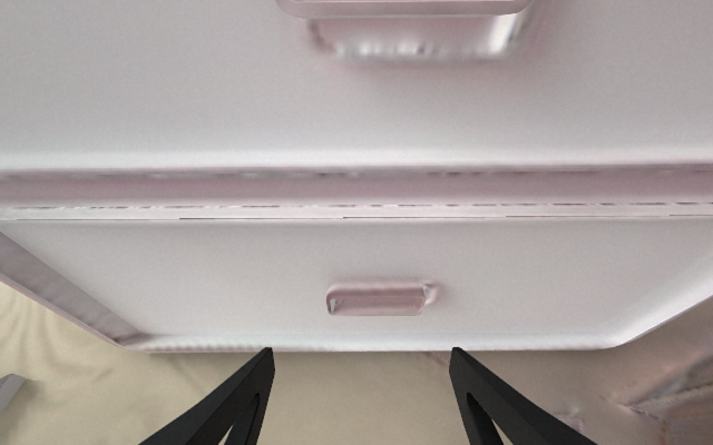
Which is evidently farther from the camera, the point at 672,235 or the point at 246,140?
the point at 672,235

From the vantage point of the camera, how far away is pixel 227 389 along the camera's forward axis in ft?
0.215

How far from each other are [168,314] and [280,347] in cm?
6.8

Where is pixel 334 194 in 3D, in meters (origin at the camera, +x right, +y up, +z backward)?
(-0.007, 0.009, -0.071)

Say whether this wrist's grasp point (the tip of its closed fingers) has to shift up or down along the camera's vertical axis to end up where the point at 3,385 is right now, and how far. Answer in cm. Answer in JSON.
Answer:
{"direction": "down", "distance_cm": 3.8}

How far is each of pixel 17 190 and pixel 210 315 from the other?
93 mm

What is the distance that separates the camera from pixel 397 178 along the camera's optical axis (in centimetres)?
6.7

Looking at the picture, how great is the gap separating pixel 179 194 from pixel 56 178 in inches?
1.35

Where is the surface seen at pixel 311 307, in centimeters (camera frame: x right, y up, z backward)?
(-2.6, -4.9, -12.8)

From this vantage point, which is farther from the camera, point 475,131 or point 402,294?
point 402,294

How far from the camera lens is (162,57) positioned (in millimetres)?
54

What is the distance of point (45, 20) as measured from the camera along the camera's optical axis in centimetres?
4.9

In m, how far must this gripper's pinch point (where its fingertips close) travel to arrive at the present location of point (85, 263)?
0.132

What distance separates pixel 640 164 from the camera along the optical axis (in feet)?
0.203

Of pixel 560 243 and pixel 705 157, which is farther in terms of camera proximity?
pixel 560 243

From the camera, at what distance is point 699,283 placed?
0.347 feet

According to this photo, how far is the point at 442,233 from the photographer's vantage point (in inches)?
3.58

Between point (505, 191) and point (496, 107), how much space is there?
25 mm

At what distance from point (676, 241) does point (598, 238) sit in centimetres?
3.5

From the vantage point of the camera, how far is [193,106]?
0.199 feet

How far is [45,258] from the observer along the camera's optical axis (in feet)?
0.329

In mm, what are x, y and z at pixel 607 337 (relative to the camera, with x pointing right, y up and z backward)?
(161, -74, -144)

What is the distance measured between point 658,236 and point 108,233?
0.225 meters

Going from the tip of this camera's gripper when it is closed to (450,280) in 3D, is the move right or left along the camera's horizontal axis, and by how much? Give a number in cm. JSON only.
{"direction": "right", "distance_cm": 4.5}

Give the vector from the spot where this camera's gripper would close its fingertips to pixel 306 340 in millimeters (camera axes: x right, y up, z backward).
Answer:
(-35, -20, -52)
